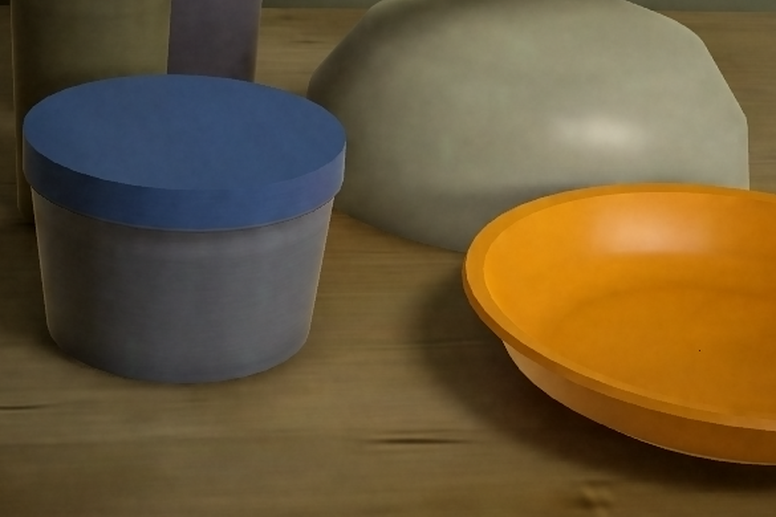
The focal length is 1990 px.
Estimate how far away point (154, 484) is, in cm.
57.7
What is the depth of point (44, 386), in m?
0.625
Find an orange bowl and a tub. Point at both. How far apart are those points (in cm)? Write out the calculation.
Orange bowl: at (567, 281), depth ≈ 70.5 cm
Tub: at (189, 289), depth ≈ 61.5 cm
Offset in the image plane ≈ 12.4 cm
Depth offset = 70.5 − 61.5 = 9.0 cm
Straight-line distance = √(offset in the image plane² + depth offset²) = √(12.4² + 9.0²) = 15.3 cm
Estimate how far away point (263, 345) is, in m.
0.638
